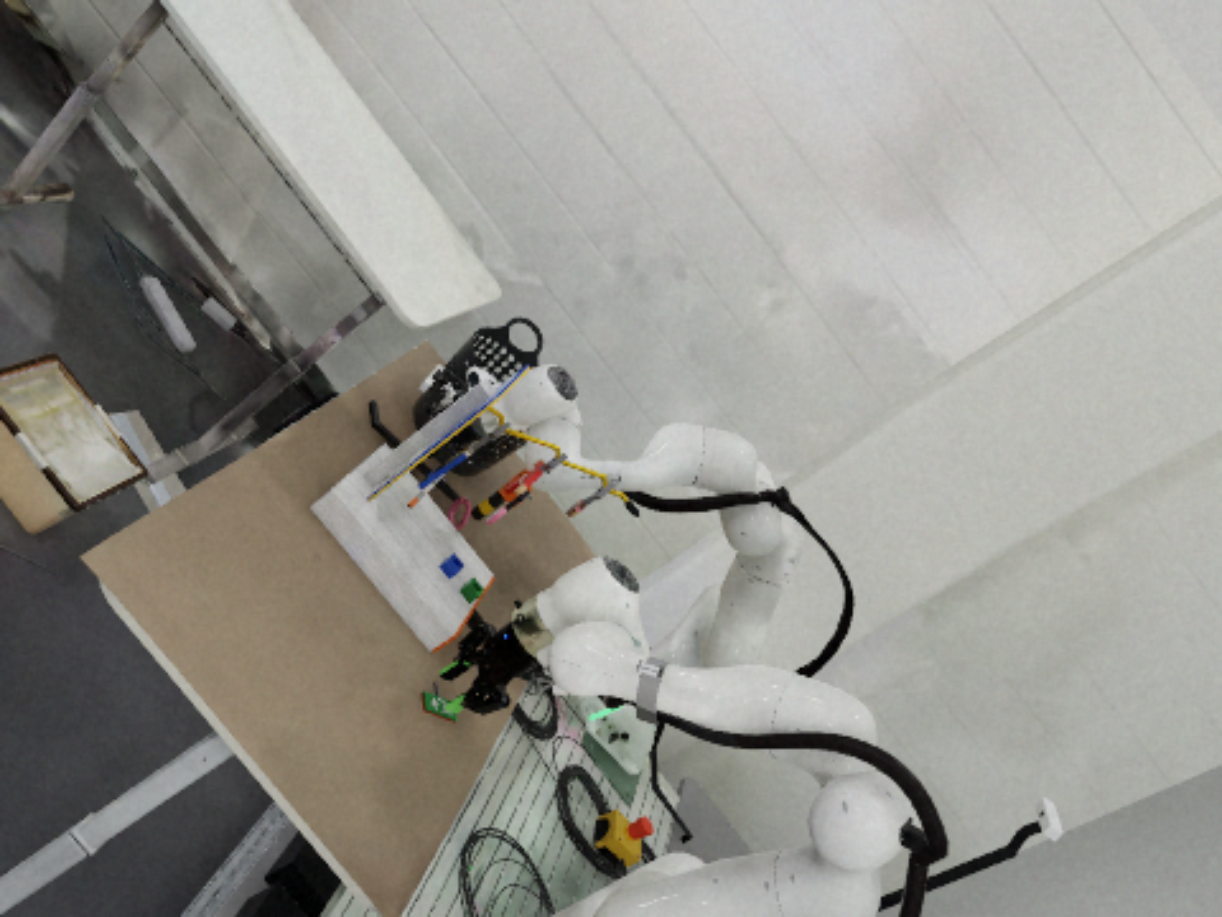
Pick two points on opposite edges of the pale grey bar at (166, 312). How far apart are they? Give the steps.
Actual size ≈ 25.5 cm
Edge pixels: (146, 278), (189, 351)
Apparent size = √((189 − 146)² + (351 − 278)²) = 85 px
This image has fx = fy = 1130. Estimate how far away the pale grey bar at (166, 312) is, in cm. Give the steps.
Depth = focal length × actual size ÷ apparent size = 1130 × 25.5 ÷ 85 = 339.0 cm
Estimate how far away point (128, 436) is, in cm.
289.8
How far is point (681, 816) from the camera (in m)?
2.46
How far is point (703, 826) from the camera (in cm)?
251.2
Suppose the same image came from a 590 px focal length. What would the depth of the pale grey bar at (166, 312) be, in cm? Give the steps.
Depth = focal length × actual size ÷ apparent size = 590 × 25.5 ÷ 85 = 177.0 cm
